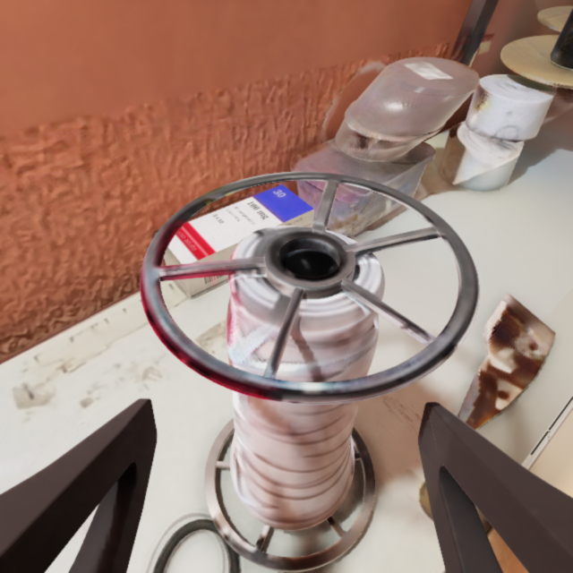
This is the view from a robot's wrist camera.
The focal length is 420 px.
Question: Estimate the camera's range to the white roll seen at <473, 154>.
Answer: 37.9 cm.

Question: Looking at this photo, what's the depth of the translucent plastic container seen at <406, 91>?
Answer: 28.5 cm.

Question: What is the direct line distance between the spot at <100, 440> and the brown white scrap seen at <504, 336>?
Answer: 25.8 cm.

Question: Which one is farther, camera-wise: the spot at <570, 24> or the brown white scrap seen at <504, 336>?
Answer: The spot at <570, 24>.

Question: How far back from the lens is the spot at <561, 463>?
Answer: 22.4 cm.

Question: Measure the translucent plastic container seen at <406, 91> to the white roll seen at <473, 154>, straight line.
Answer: 12.8 cm.

